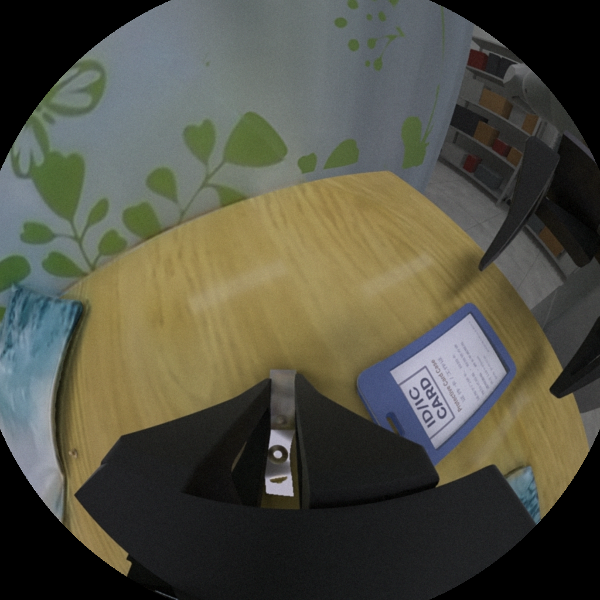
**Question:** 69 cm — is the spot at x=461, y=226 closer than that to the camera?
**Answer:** No

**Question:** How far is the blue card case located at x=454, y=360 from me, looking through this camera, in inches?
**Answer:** 4.3 in or so.

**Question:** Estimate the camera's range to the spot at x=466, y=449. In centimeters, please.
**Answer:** Approximately 8.7 cm.

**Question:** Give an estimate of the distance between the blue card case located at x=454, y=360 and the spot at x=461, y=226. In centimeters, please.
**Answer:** I get 180.7 cm.

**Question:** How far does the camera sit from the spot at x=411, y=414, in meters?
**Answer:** Roughly 0.095 m from the viewpoint.

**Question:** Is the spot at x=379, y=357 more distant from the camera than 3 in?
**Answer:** Yes

